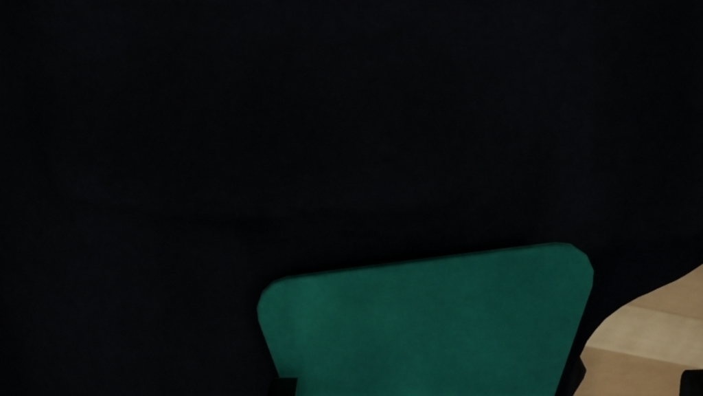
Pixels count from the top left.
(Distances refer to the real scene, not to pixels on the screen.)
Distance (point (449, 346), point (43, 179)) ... 11 cm
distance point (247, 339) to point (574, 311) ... 8 cm
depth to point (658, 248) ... 19 cm
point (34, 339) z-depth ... 18 cm
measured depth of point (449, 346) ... 15 cm
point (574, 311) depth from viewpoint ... 15 cm
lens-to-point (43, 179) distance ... 18 cm
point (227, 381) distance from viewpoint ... 16 cm
